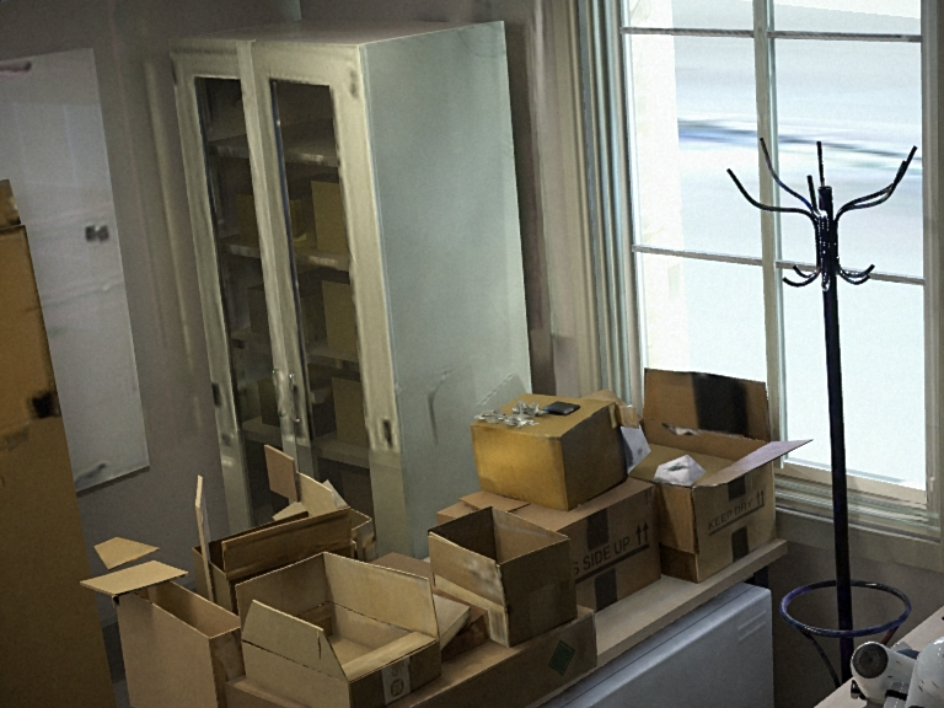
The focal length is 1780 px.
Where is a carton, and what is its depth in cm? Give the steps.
Pixel: (502, 548)
Endpoints: (452, 594), (571, 549)
Size in the image = √((571 - 452)² + (594 - 549)²) = 127 px
Physical size ≈ 29.1 cm
Depth = focal length · physical size / size in the image = 1780 · 29.1 / 127 = 407.9 cm
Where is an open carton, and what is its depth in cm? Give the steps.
Pixel: (727, 427)
Endpoints: (700, 583), (733, 377)
Size in the image = √((733 - 700)² + (583 - 377)²) = 209 px
Physical size ≈ 56.2 cm
Depth = focal length · physical size / size in the image = 1780 · 56.2 / 209 = 478.6 cm
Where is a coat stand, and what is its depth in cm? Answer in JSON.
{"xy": [825, 218], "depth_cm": 405.4}
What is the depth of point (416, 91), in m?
4.522
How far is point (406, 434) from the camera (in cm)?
465.7
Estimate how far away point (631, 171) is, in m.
4.850
